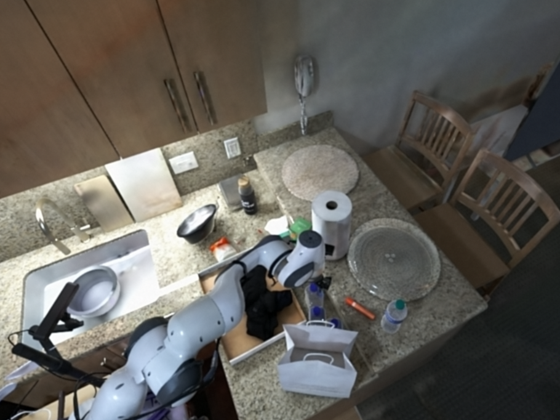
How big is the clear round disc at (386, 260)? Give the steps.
Physical span: about 32.8 cm
Edges: (352, 243), (428, 282)
Span in the image = sqrt((428 - 352)^2 + (282 - 243)^2) = 85 px
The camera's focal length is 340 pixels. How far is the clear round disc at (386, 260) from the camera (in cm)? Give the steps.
Distance = focal length * physical span / span in the image = 340 * 32.8 / 85 = 131.2 cm
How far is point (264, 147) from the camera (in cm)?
182.9
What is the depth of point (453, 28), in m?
1.877
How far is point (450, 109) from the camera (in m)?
1.862
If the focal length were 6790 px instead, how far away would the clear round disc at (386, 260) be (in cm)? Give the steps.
Distance = focal length * physical span / span in the image = 6790 * 32.8 / 85 = 2620.1 cm
